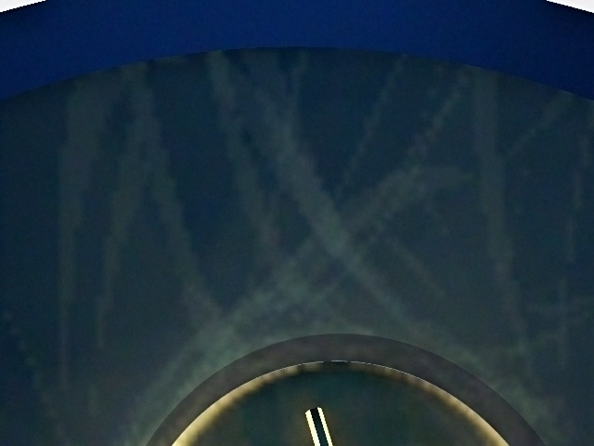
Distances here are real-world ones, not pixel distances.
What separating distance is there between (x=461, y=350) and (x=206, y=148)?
71 millimetres

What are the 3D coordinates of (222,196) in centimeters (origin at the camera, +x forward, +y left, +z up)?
(7.4, 0.9, 0.3)

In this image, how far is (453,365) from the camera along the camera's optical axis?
0.404 feet

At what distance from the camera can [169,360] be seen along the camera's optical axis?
0.098 m

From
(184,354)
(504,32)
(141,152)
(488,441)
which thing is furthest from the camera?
(488,441)

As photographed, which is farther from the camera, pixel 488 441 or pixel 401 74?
pixel 488 441

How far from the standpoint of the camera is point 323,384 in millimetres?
137

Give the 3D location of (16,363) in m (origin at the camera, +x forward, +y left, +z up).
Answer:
(0.053, 0.023, -0.012)

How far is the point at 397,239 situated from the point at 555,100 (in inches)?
1.39

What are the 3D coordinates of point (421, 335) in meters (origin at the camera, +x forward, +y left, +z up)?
(0.119, -0.023, -0.021)

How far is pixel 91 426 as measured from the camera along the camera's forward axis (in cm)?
8.0

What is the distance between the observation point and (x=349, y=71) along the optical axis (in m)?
0.063

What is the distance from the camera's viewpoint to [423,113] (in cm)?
6.8

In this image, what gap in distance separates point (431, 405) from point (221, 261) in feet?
0.230

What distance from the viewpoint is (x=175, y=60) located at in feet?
0.176

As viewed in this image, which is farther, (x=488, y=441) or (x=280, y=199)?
(x=488, y=441)

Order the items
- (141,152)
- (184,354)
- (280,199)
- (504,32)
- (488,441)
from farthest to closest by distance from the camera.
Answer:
(488,441)
(184,354)
(280,199)
(141,152)
(504,32)

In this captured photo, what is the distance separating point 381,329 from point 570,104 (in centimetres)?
7.0

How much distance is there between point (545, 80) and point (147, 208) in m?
0.054

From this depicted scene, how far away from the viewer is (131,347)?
82 millimetres

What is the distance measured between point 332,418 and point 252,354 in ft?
0.078

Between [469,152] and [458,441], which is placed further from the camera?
[458,441]

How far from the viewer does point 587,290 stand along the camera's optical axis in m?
0.078
